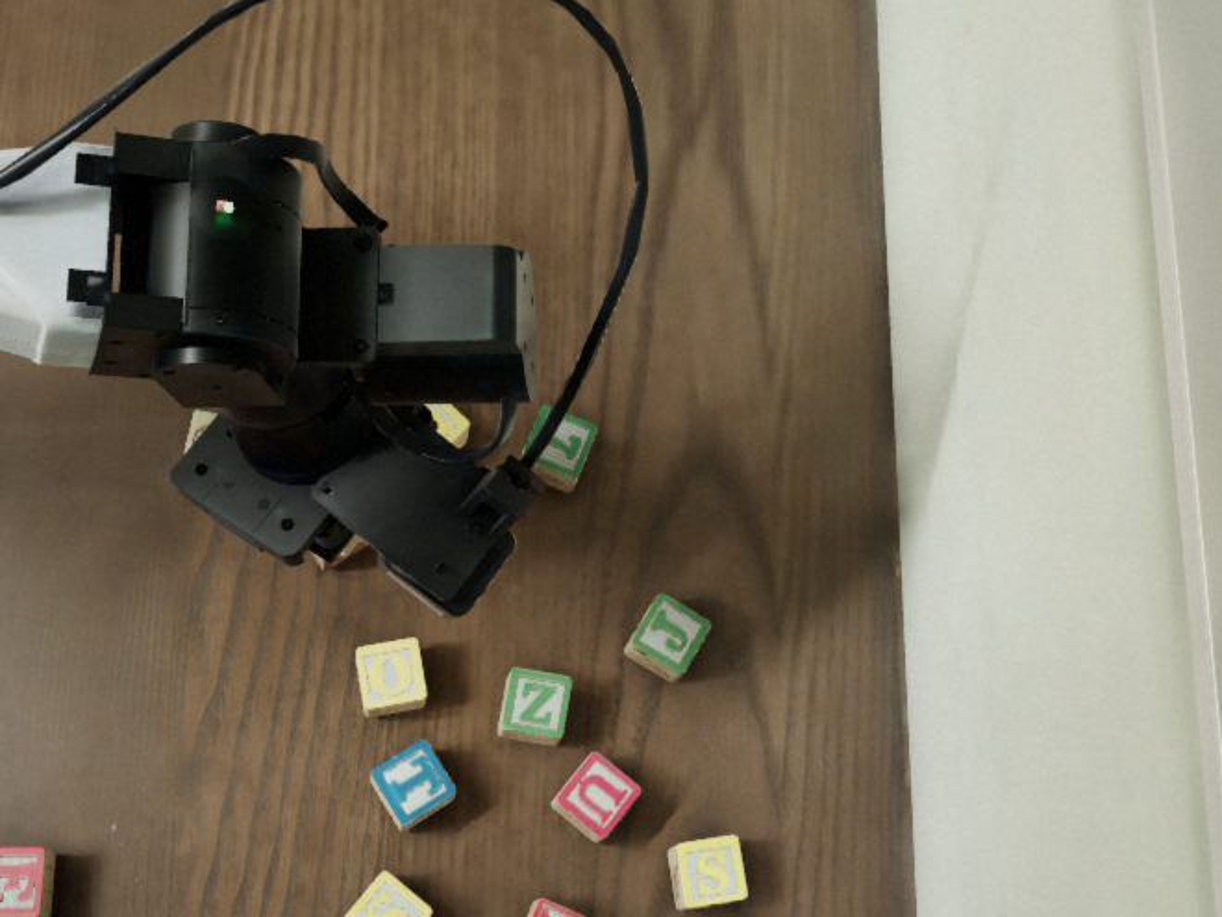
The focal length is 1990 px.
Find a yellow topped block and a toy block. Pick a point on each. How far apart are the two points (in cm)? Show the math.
Yellow topped block: pixel (704, 873), depth ≈ 93.1 cm
Toy block: pixel (671, 625), depth ≈ 96.3 cm
Difference across the image ≈ 11.3 cm
Depth difference = 96.3 - 93.1 = 3.2 cm
Distance = √(difference across the image² + depth difference²) = √(11.3² + 3.2²) = 11.7 cm
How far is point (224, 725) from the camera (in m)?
0.95
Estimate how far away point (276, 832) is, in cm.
93.5
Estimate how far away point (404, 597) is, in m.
0.98
